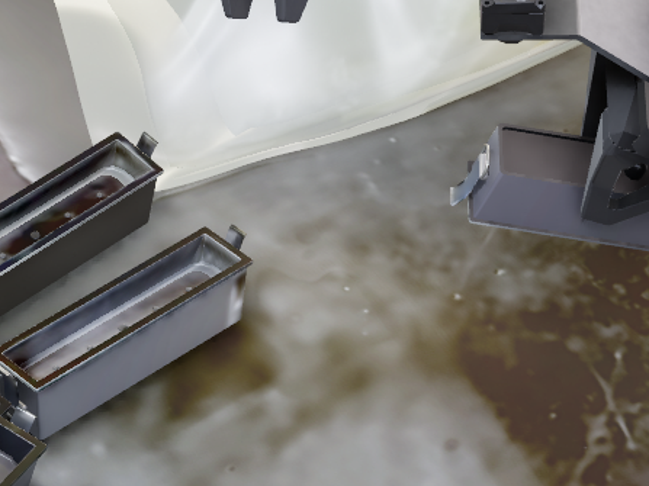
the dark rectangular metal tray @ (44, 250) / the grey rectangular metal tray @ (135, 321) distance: 0.05 m
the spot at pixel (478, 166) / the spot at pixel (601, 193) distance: 0.06 m
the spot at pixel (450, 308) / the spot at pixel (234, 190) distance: 0.12 m
